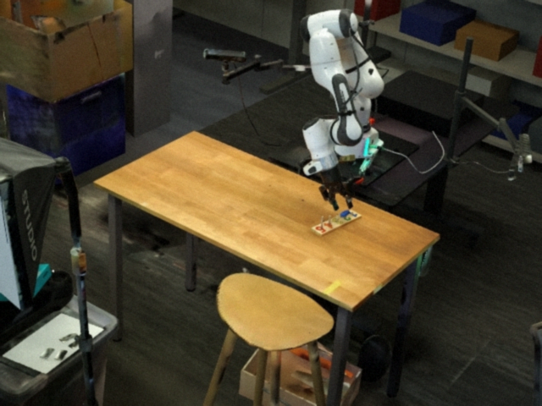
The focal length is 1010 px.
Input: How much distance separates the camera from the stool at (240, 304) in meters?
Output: 3.21
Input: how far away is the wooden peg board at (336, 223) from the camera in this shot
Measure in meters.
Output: 3.72
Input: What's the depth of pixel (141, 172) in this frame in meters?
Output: 3.97
